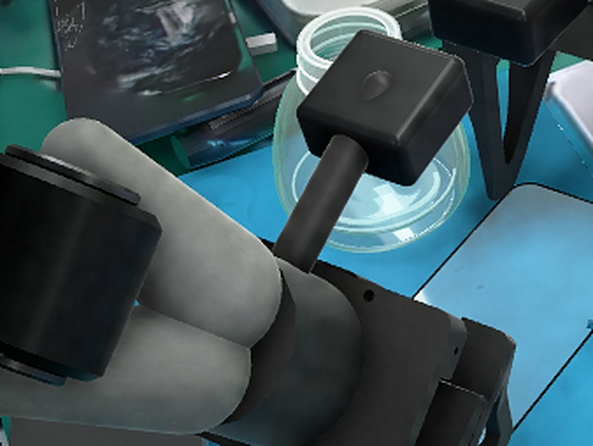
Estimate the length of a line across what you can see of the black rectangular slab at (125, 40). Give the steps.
Real size: about 8.3 cm
Opposite edges: (58, 63), (231, 5)
Apparent size = sqrt((231 - 58)^2 + (63 - 5)^2) = 182 px
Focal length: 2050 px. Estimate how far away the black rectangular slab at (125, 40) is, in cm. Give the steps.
Distance from the camera = focal length * real size / apparent size = 2050 * 8.3 / 182 = 93.5 cm
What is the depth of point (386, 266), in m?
0.819
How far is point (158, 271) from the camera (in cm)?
58.1
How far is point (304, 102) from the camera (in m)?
0.650
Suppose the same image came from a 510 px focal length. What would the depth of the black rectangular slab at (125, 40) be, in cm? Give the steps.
Distance from the camera = focal length * real size / apparent size = 510 * 8.3 / 182 = 23.3 cm
